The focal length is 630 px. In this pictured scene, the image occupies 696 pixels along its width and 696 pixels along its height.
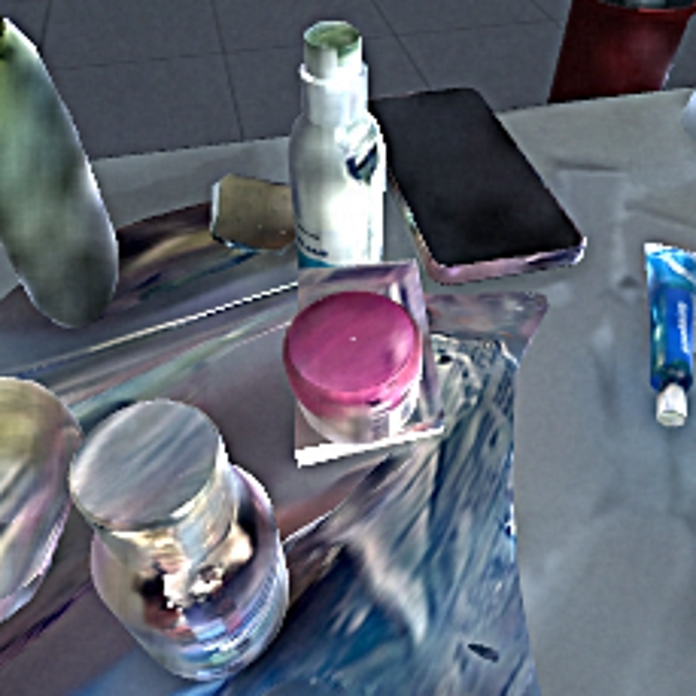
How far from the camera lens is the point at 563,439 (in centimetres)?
23.9

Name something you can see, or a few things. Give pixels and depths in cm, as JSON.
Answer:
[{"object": "small rounded bottle", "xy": [214, 551], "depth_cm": 14.4}, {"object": "white spray bottle", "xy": [344, 211], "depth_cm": 25.2}, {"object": "green rounded cylinder", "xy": [1, 86], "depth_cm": 21.2}]

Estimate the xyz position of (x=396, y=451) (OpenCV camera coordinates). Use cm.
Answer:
(1.7, 3.6, 21.9)

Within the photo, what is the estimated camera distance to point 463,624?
0.621 ft

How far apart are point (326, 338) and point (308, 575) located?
0.075 metres

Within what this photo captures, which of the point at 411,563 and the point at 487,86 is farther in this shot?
the point at 487,86

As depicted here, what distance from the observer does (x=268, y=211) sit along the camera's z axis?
33.0cm

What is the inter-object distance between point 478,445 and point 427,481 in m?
0.024

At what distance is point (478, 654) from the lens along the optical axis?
185 mm

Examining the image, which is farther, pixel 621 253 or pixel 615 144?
pixel 615 144

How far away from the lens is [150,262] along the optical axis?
0.307m

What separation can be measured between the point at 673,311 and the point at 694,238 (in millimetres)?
73

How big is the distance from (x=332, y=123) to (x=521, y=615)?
18.0cm

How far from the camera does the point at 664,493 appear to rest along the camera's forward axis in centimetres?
22.3

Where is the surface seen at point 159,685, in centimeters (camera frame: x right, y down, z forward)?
(-5.4, 9.7, 18.0)

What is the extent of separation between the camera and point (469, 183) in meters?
0.330

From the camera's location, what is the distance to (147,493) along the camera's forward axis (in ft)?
0.421

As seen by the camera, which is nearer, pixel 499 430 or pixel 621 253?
pixel 499 430
